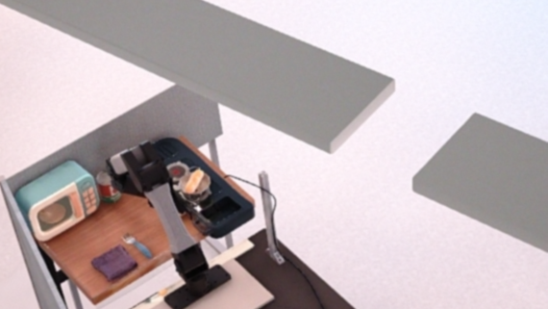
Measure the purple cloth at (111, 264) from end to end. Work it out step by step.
Physical span ~ 10.1 cm
Edges: (100, 272), (129, 254)
Apparent span = sqrt((129 - 100)**2 + (272 - 254)**2) = 34 px
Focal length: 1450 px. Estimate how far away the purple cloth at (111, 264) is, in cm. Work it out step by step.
Distance = focal length * physical span / apparent span = 1450 * 10.1 / 34 = 430.7 cm
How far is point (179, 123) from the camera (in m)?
4.661
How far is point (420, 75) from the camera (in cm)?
584.1
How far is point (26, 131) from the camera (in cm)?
588.0
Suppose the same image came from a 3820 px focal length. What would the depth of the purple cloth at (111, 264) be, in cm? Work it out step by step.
Distance = focal length * physical span / apparent span = 3820 * 10.1 / 34 = 1134.8 cm
